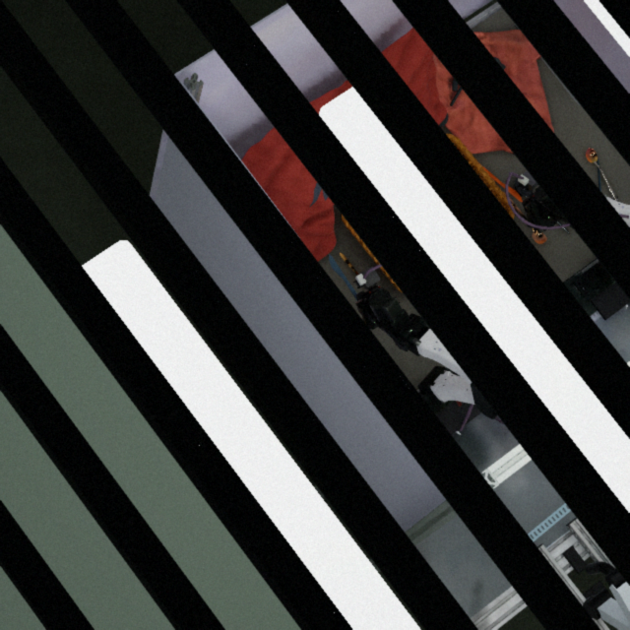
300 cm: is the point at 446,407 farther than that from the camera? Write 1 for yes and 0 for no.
1
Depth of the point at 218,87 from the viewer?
The point at 218,87 sits about 397 cm away.
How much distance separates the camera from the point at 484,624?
About 442 cm.
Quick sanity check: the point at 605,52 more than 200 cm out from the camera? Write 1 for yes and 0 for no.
1
